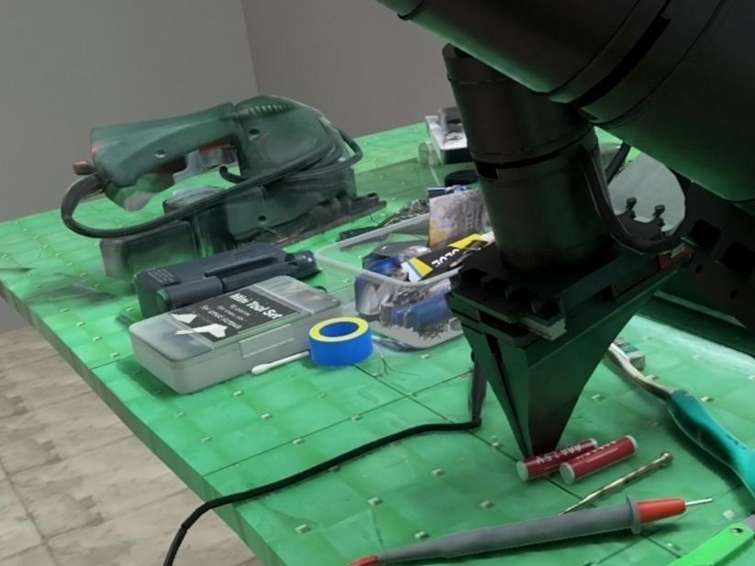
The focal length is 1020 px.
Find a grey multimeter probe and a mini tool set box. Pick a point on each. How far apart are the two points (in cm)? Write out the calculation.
Grey multimeter probe: pixel (535, 533), depth ≈ 45.3 cm
Mini tool set box: pixel (262, 312), depth ≈ 69.6 cm
Gap across the image ≈ 19.4 cm
Depth gap = 69.6 - 45.3 = 24.3 cm
Straight-line distance = √(gap across the image² + depth gap²) = √(19.4² + 24.3²) = 31.1 cm
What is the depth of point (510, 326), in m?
0.47
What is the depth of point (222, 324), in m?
0.68
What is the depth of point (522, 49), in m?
0.19
